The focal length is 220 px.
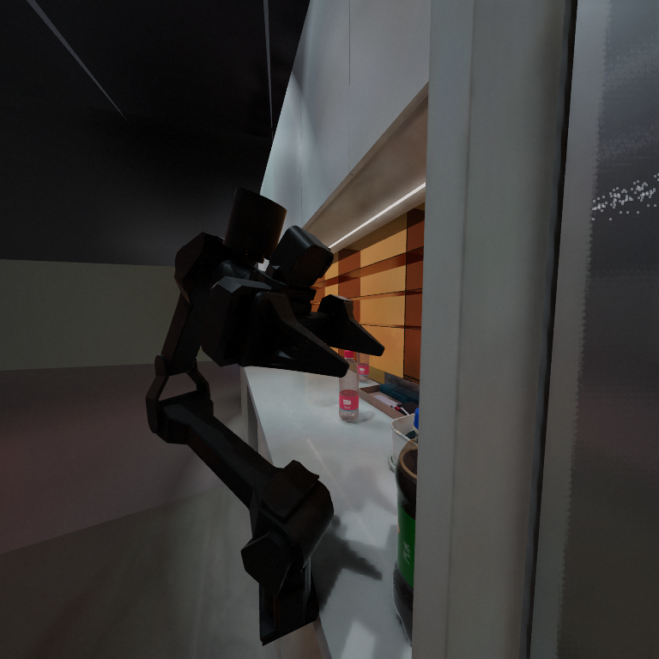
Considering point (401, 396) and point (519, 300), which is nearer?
point (519, 300)

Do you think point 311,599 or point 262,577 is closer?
point 262,577

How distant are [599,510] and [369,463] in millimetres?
462

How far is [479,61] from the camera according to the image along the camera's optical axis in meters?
0.08

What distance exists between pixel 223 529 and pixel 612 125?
174.5 centimetres

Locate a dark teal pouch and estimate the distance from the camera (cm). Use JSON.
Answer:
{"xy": [402, 397], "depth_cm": 79.7}

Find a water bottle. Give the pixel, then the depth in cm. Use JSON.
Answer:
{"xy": [347, 413], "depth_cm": 67.1}

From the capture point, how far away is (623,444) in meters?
0.08

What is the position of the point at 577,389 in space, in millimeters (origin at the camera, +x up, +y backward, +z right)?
(-27, -94, 109)

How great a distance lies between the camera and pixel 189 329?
320 millimetres

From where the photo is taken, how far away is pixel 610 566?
8.8cm

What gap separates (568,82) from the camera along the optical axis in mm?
100

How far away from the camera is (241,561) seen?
102.5 cm

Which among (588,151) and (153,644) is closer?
(588,151)

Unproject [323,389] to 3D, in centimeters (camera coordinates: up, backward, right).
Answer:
(-27.1, -97.6, -2.5)

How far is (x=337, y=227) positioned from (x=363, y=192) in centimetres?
30.6

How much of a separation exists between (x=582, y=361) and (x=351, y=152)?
699 mm

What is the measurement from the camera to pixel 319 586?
269mm

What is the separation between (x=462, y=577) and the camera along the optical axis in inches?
3.74
